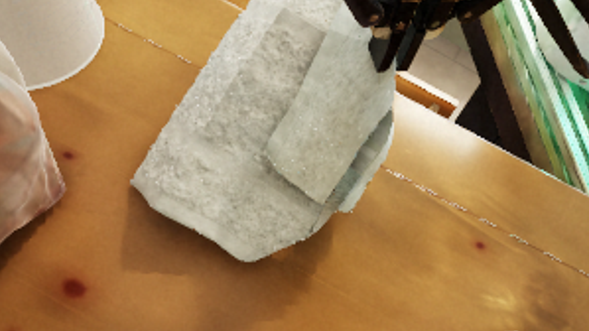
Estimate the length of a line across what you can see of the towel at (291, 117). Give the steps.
Actual size ~ 14.8 cm
Edges: (207, 61), (374, 173)
Size in pixels = sqrt((374 - 207)**2 + (173 - 61)**2) = 201 px
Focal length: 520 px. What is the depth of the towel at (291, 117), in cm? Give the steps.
Distance from the camera = focal length * actual size / size in pixels = 520 * 14.8 / 201 = 38.3 cm
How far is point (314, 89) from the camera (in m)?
0.347
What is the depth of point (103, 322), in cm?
34.3
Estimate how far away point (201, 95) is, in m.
0.371
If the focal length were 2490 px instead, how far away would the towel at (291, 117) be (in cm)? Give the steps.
Distance from the camera = focal length * actual size / size in pixels = 2490 * 14.8 / 201 = 183.3 cm
